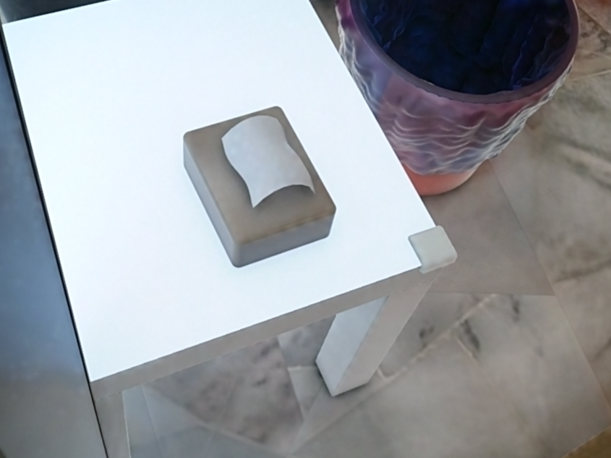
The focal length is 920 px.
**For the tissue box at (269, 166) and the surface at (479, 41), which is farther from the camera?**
surface at (479, 41)

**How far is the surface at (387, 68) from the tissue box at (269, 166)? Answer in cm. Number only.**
32.6

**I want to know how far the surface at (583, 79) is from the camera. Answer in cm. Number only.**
133.4

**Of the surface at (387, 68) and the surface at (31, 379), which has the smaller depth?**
surface at (31, 379)

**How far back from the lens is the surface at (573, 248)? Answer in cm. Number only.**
119.6

